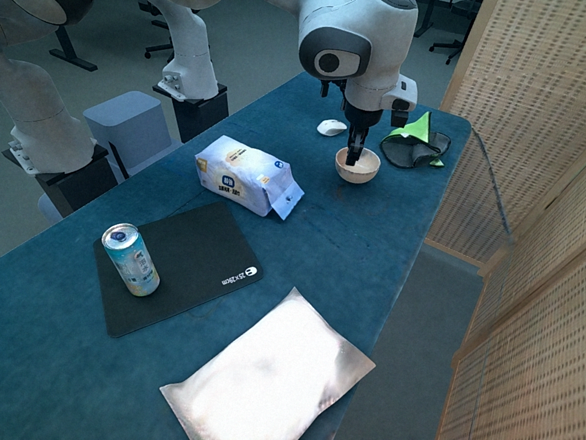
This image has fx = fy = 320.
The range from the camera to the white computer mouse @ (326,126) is 1002 millimeters.
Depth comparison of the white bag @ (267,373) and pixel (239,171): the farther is pixel (239,171).
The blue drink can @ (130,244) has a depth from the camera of 499 millimeters.
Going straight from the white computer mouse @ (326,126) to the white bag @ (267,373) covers 756 millimeters.
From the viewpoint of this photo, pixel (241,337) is 532 millimeters away.
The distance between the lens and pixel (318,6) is 493 millimeters.
